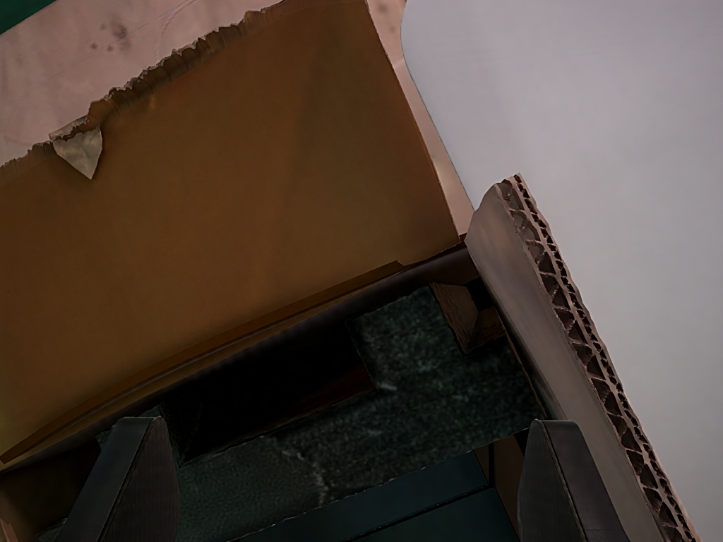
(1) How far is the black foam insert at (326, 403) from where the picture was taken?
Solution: About 34.4 centimeters.
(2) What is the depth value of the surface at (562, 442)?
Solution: It's roughly 8.3 centimeters from the lens.
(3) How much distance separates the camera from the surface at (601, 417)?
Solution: Somewhere near 13.5 centimeters.
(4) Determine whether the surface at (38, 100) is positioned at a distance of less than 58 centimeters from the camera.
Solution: No
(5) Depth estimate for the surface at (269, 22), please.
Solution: I'd say 30.1 centimeters.
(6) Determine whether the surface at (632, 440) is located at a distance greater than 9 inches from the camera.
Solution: No
